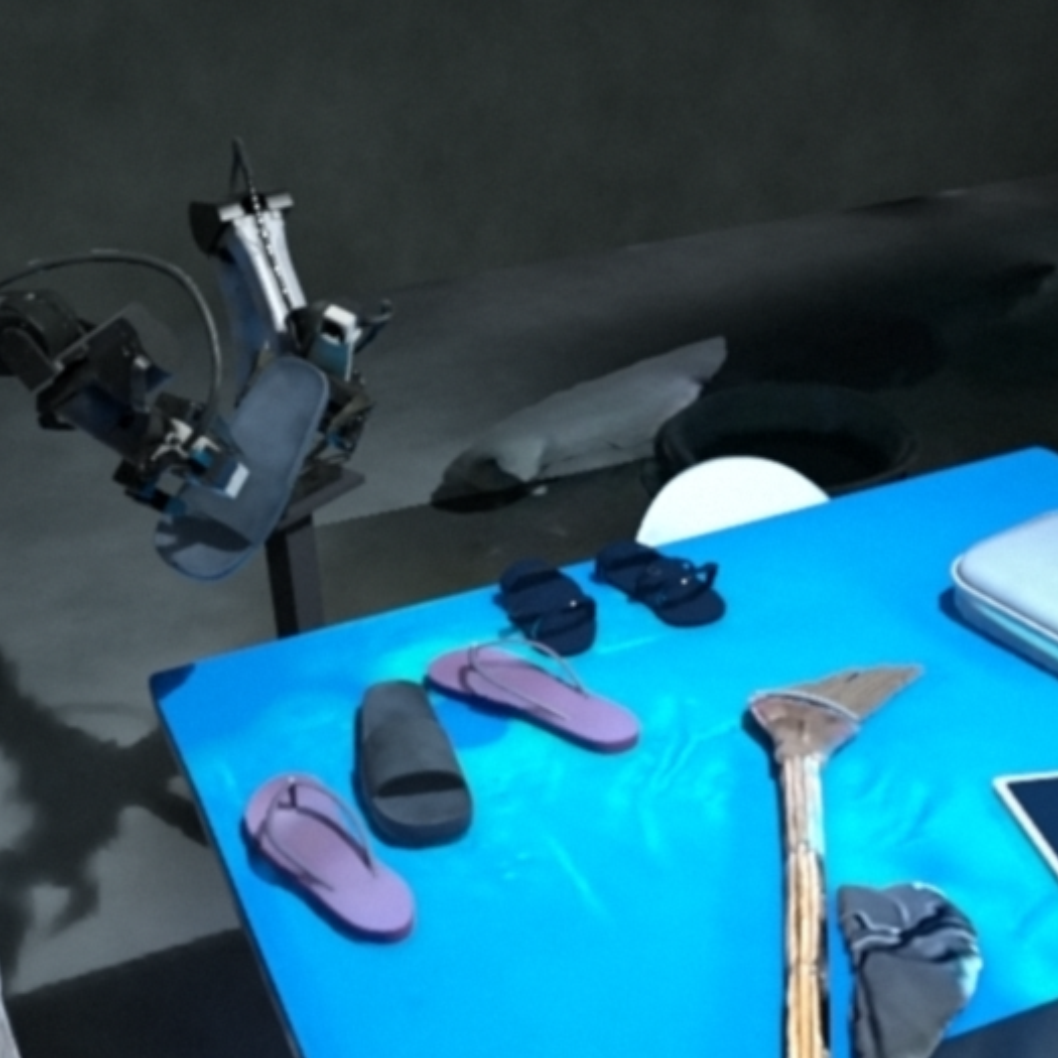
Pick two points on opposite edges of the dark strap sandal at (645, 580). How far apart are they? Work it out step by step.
Physical size ~ 17.2 cm
Edge pixels: (594, 566), (725, 603)
Apparent size = sqrt((725 - 594)**2 + (603 - 566)**2) = 136 px
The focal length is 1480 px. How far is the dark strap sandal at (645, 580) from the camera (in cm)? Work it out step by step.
Depth = focal length * physical size / apparent size = 1480 * 17.2 / 136 = 187.2 cm
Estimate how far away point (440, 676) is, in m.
1.623
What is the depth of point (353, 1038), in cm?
122.7
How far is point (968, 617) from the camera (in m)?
1.664
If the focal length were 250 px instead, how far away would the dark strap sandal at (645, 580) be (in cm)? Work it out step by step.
Depth = focal length * physical size / apparent size = 250 * 17.2 / 136 = 31.6 cm
